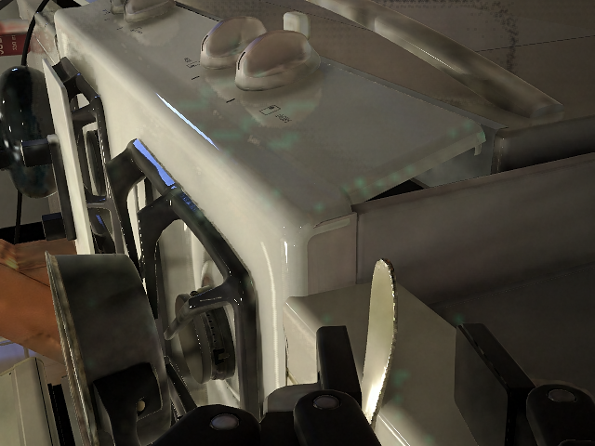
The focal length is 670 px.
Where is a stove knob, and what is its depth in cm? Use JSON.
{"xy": [288, 56], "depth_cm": 42.1}
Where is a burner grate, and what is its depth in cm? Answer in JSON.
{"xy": [134, 168], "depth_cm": 52.4}
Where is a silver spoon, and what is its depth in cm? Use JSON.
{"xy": [376, 362], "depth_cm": 21.7}
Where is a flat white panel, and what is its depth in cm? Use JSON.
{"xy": [65, 150], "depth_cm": 75.7}
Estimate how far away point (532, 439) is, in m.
0.123
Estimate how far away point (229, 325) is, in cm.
45.8
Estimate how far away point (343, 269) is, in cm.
28.5
